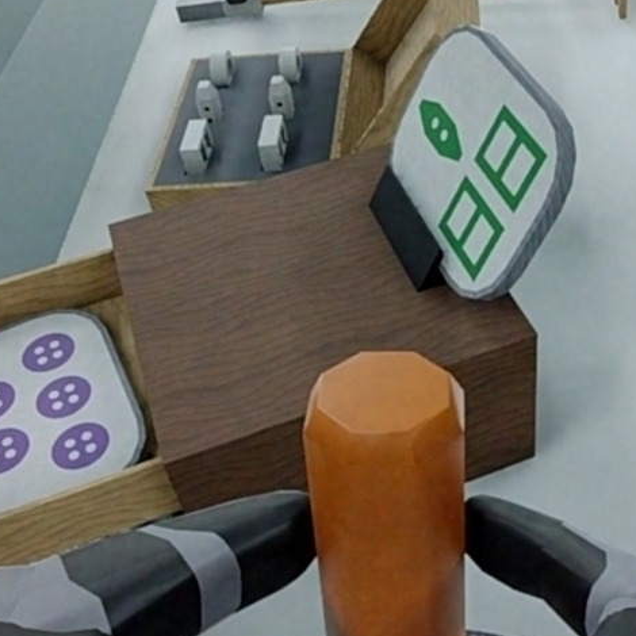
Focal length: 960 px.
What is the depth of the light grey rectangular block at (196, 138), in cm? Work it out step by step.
Physical size ≈ 3.5 cm
Edges: (196, 120), (196, 174)
Size in pixels = 174 - 120 = 54 px
Distance = focal length × physical size / size in pixels = 960 × 3.5 / 54 = 62.2 cm
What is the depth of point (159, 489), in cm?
37.0
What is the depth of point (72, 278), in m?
0.453
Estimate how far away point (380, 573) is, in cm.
13.5
